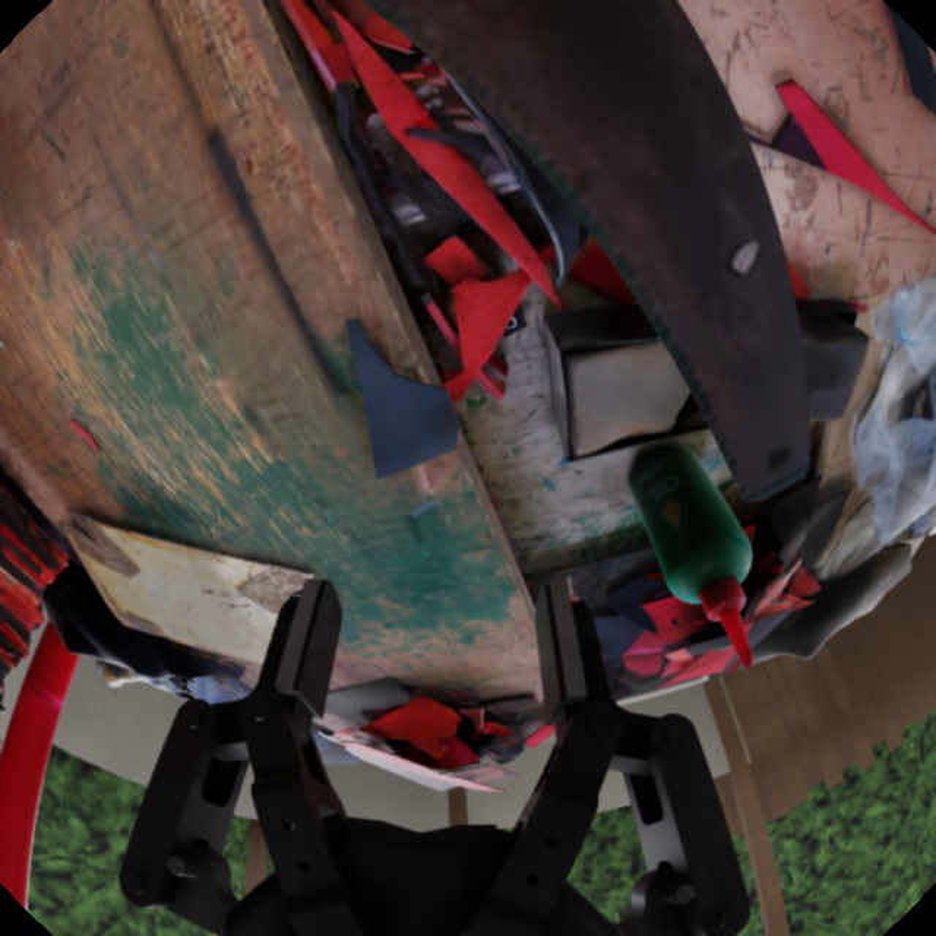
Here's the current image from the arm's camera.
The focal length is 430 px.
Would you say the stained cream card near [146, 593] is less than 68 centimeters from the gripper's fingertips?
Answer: yep
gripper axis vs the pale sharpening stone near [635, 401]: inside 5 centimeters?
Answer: nope
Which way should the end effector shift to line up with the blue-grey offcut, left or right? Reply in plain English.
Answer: Going by the photo, left.
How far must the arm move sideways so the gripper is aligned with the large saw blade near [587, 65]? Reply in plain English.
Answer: About 3.6 centimeters right, I think.
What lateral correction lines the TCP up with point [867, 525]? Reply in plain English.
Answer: Around 39.4 centimeters right.
